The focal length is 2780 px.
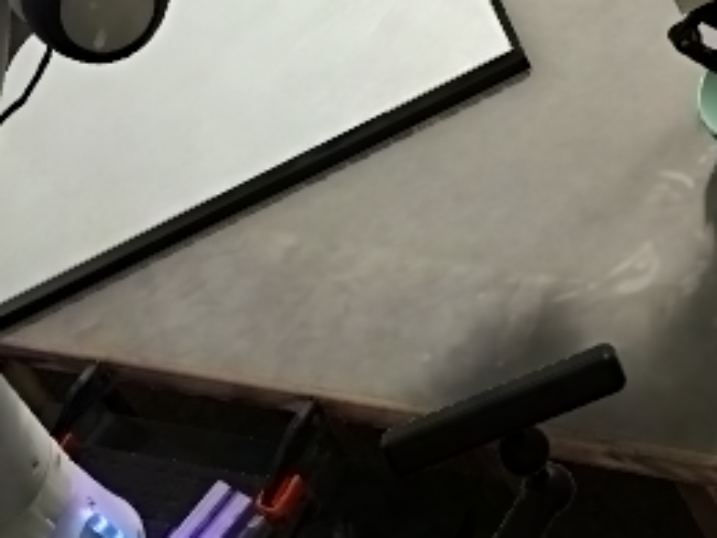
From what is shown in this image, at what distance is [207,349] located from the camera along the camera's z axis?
247.4cm

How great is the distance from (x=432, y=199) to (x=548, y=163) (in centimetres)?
11.0

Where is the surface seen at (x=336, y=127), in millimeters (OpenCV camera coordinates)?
(-20, -130, 2565)

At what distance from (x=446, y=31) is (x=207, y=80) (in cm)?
24.7

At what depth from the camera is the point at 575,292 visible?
2.35 metres

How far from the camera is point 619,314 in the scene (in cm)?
231.1

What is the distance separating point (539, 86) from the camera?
2.51 meters

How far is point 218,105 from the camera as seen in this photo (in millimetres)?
2647

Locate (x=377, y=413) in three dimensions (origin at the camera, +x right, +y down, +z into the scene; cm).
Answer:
(1.6, 12.2, 235.9)

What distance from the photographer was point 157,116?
2.67m

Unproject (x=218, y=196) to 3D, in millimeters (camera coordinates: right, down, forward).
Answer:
(-129, -67, 2569)

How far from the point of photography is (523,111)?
2.50 metres

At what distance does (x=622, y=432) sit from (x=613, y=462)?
2.9cm

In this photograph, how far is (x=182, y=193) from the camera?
2.59 meters

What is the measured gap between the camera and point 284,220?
2537mm

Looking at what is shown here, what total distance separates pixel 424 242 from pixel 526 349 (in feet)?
0.57

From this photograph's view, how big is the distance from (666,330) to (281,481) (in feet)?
1.14
